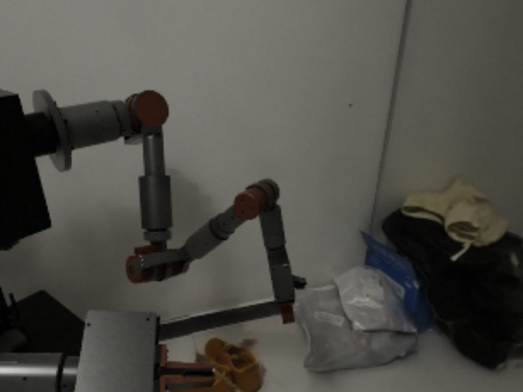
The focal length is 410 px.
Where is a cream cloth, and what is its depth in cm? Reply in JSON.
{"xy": [488, 222], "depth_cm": 146.9}
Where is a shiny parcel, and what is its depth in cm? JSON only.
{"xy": [380, 295], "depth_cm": 157.4}
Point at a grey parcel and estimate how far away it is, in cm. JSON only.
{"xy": [334, 340], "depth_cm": 146.4}
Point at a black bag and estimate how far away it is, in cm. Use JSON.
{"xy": [481, 314], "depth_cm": 142.0}
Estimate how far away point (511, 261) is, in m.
1.403
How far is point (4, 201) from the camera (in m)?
0.777
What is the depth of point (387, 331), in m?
1.515
